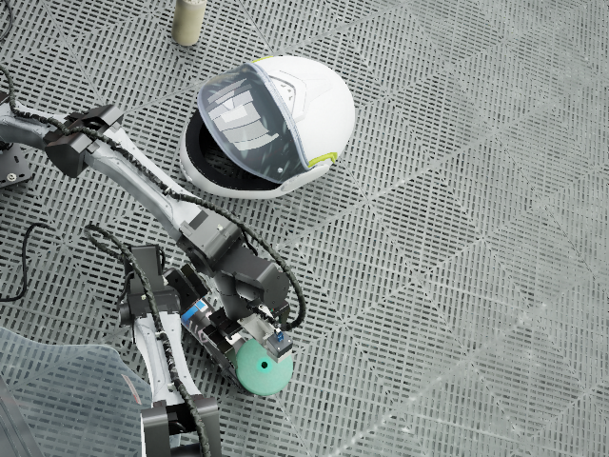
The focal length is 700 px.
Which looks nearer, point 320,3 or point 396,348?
point 396,348

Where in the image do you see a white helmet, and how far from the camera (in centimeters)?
[297, 129], 128.0 centimeters

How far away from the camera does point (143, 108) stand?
1.462 meters

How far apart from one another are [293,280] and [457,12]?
1.134 m

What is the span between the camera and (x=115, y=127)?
1.004 metres

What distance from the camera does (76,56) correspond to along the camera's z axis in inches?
57.58

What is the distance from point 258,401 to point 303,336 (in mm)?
155

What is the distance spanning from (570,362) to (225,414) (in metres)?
0.767

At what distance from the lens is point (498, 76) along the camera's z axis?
176.6 cm

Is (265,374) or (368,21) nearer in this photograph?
(265,374)

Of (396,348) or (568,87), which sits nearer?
(396,348)

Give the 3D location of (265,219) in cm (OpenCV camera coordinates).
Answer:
(-8.2, -1.9, 145.6)

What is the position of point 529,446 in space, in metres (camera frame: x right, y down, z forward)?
(0.460, 0.445, 1.431)

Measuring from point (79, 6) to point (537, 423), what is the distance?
1315mm

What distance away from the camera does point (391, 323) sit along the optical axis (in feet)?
4.736

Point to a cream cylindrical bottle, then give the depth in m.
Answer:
[182, 29], 1.487 m

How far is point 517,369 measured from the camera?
4.882ft

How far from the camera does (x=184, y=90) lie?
1.505m

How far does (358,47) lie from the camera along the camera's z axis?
1.673m
